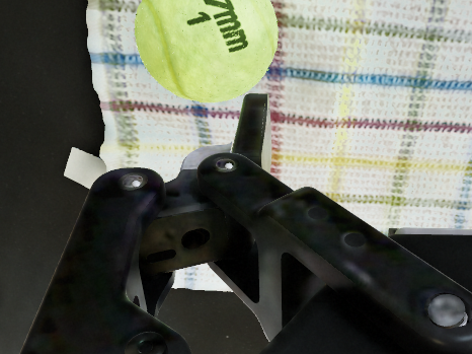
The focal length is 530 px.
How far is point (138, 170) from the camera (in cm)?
11.1
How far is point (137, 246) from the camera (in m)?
0.095
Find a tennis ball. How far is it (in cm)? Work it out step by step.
Pixel: (207, 52)
Edges: (139, 3), (272, 58)
Size in pixels = √((272 − 139)² + (58 − 3)²) = 144 px
Real size ≈ 6.3 cm
Distance from the camera = focal length × real size ÷ size in pixels = 530 × 6.3 ÷ 144 = 23.2 cm
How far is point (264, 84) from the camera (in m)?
0.303
